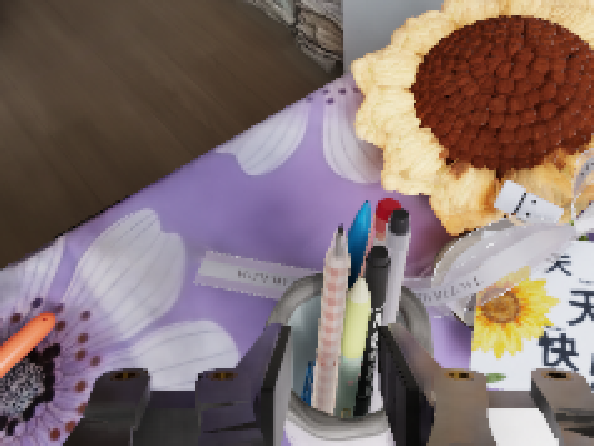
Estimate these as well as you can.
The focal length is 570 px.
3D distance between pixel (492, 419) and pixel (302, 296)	15.0 cm.
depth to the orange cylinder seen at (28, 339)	35.3 cm.
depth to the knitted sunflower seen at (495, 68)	35.0 cm.
